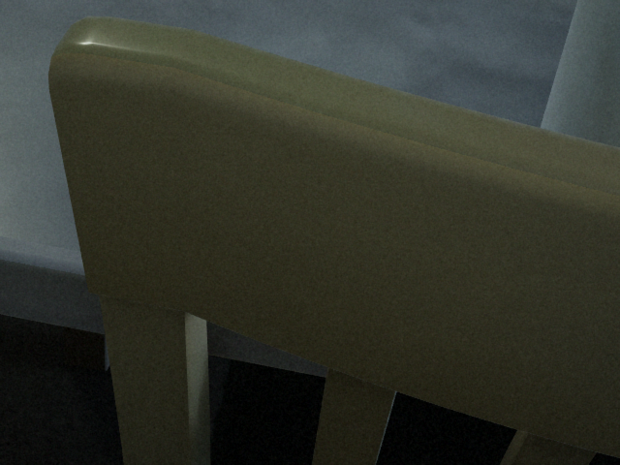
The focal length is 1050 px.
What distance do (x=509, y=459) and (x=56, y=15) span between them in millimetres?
320

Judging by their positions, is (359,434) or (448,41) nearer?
(359,434)

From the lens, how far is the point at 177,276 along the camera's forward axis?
293 mm

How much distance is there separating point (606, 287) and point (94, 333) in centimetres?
112.0

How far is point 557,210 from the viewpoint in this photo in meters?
0.214

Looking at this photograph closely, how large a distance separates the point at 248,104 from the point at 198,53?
19 mm

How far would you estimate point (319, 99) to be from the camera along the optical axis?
0.739ft

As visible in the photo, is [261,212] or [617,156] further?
[261,212]

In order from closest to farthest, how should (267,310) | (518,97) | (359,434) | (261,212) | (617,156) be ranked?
1. (617,156)
2. (261,212)
3. (267,310)
4. (359,434)
5. (518,97)

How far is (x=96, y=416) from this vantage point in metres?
1.281

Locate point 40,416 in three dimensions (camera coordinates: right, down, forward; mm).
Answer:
(-326, 222, 1272)

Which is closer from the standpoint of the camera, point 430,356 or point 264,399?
point 430,356

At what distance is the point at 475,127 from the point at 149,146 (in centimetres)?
7.8

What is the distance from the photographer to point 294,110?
22.4 cm

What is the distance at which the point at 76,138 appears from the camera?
252 mm

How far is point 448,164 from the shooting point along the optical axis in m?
0.217

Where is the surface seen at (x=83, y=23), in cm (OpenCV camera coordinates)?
(-5.2, -4.8, 24.3)

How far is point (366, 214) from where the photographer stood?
23.7 cm

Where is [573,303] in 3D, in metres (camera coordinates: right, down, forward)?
(0.059, 0.016, 0.235)

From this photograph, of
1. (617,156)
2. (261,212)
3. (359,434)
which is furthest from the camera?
(359,434)

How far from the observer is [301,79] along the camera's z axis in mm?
231

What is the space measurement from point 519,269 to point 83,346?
3.721 feet
